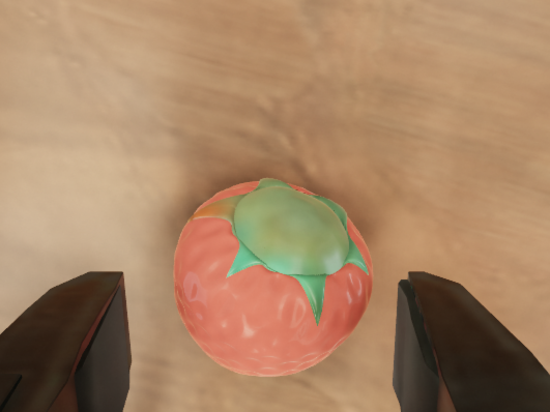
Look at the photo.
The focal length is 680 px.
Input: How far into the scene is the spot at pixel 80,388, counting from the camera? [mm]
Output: 101
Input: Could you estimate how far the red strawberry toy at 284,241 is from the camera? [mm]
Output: 122
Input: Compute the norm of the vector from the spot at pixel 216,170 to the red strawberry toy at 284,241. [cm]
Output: 3.6
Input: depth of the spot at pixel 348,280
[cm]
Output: 12.7
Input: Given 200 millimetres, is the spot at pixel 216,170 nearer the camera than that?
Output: Yes
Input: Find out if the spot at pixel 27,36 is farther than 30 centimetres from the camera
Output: No
